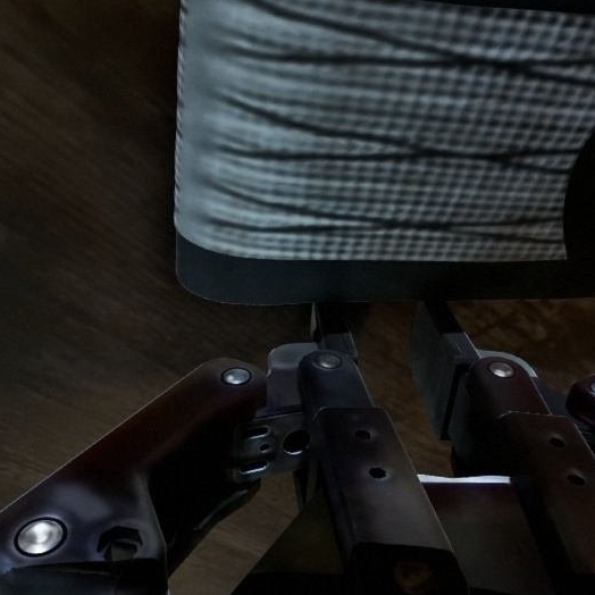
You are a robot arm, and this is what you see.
- Which is farther from the spot the photo was taken from, the surface at (358, 417) or the surface at (235, 559)?
- The surface at (235, 559).
- Which is farther from the spot the photo was taken from, the surface at (294, 53) or the surface at (434, 402)?
- The surface at (434, 402).
- Which is farther from the spot the photo was taken from, the surface at (570, 277) or the surface at (500, 30)?
- The surface at (570, 277).
- Guess how far the surface at (50, 478) is from the lens.
- 8.8 centimeters.
